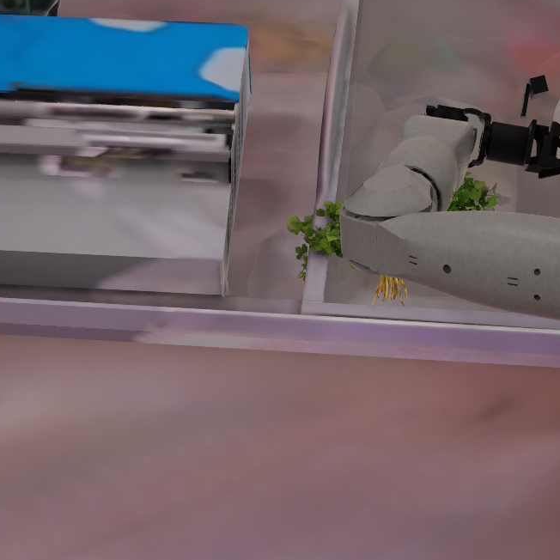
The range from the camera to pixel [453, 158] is 2.25m.
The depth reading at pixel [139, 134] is 2.62m.
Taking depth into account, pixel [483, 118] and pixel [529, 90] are 0.08m apart.
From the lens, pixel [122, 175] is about 2.64m away.
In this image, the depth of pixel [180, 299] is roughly 2.62m.
